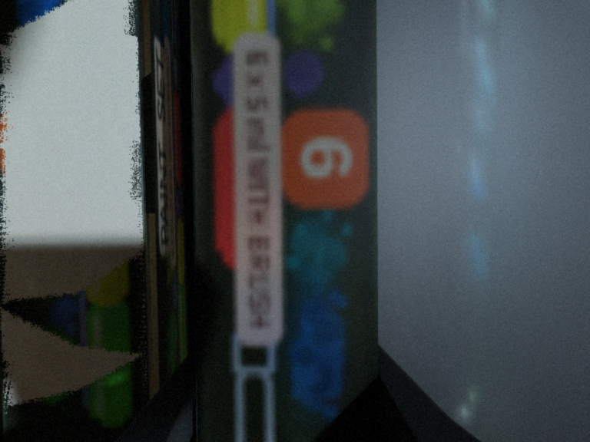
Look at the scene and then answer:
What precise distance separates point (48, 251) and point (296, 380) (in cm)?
6.7

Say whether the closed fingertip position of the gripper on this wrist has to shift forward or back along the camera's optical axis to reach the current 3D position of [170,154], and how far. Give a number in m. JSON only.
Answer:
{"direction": "forward", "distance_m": 0.028}

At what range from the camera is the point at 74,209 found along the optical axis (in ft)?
0.397

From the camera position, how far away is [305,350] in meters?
0.092

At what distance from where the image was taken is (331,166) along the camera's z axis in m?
0.091

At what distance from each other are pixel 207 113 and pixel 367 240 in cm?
3.6

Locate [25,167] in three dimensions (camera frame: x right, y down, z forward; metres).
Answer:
(-0.062, -0.012, 0.120)

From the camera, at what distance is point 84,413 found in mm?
122

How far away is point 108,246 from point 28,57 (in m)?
0.047

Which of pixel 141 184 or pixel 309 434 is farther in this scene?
pixel 141 184

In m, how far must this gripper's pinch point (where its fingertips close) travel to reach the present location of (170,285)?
0.042

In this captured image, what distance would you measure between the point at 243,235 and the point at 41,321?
6.1cm

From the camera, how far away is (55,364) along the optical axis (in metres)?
0.122

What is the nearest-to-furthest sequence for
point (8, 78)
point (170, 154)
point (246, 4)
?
point (246, 4), point (8, 78), point (170, 154)

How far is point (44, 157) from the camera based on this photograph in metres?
0.120

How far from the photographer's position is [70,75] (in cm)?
12.0

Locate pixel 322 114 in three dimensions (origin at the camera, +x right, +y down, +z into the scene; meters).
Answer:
(0.005, -0.019, 0.091)

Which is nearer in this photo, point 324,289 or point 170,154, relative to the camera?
point 324,289

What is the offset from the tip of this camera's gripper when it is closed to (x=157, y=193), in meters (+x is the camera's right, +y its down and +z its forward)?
(-0.030, -0.039, 0.011)

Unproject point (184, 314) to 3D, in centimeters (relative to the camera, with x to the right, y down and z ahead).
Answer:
(-3.4, 2.8, 15.9)

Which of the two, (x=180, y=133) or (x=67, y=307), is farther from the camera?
(x=180, y=133)

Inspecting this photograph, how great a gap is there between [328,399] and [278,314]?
1.8 centimetres

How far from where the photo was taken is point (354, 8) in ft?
0.296

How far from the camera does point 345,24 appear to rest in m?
0.090

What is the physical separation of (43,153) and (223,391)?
0.070 metres

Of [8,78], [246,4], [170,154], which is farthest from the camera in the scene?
[170,154]

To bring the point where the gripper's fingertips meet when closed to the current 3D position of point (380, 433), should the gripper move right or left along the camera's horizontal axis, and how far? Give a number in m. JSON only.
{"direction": "right", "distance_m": 0.019}
